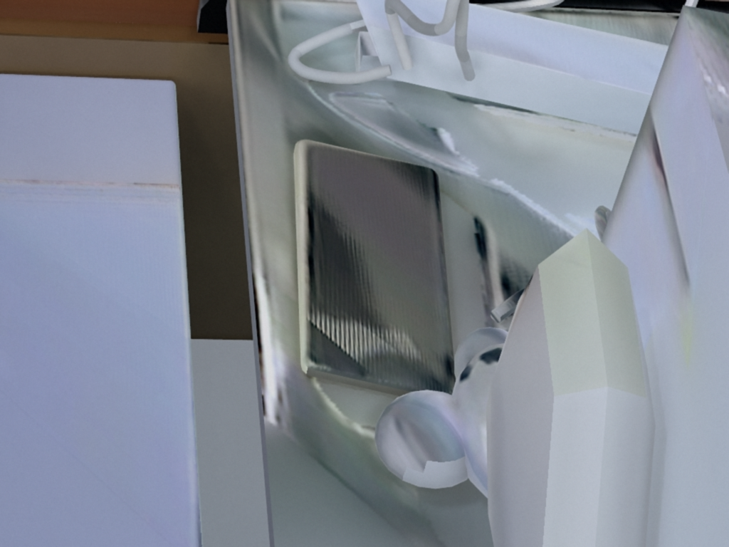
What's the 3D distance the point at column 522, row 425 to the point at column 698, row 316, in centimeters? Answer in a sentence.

The direct distance between the point at column 522, row 425 and the point at column 698, row 316 works out to 10 centimeters.

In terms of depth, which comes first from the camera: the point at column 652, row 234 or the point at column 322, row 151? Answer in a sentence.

When the point at column 652, row 234 and the point at column 322, row 151 are compared by distance to the camera, the closer is the point at column 652, row 234.

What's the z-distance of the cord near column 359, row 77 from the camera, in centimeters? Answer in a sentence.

In this image, the depth of the cord near column 359, row 77 is roughly 130 centimeters.

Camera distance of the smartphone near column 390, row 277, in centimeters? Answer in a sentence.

The smartphone near column 390, row 277 is at a depth of 122 centimeters.

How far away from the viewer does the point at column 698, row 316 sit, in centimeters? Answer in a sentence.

The distance between the lens and the point at column 698, row 316 is 102 centimeters.

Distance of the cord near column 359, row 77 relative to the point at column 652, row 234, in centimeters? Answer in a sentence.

Between the point at column 652, row 234 and the cord near column 359, row 77, the distance is 27 centimeters.

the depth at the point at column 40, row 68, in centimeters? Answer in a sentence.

The range from the camera to the point at column 40, row 68 is 141 centimeters.

